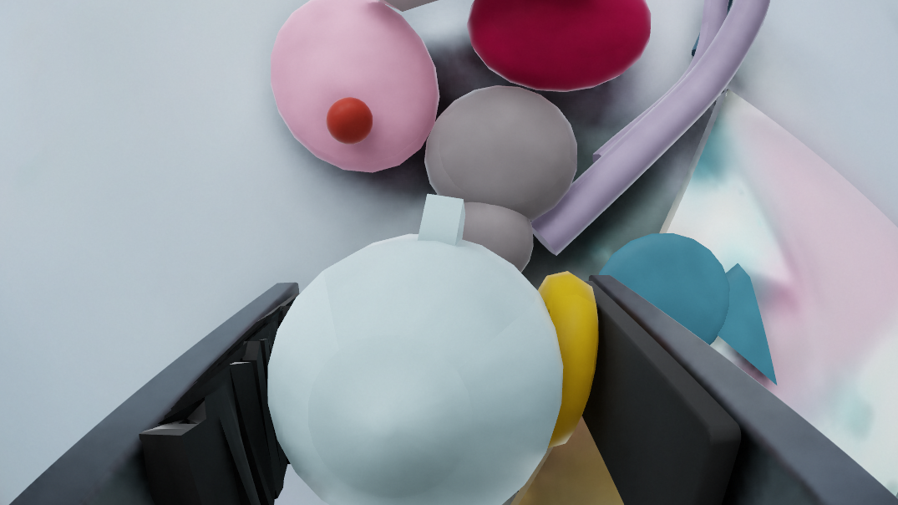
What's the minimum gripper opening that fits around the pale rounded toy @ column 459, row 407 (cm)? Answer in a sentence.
Side to side, the width of the pale rounded toy @ column 459, row 407 is about 3.0 centimetres.
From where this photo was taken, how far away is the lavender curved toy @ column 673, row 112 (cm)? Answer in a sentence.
The distance from the camera to the lavender curved toy @ column 673, row 112 is 10.5 centimetres.
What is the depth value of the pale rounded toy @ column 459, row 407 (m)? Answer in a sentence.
The distance between the lens and the pale rounded toy @ column 459, row 407 is 0.034 metres.
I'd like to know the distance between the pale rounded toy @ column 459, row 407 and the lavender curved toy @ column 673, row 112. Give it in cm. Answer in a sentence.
The distance of the pale rounded toy @ column 459, row 407 from the lavender curved toy @ column 673, row 112 is about 10.5 centimetres.
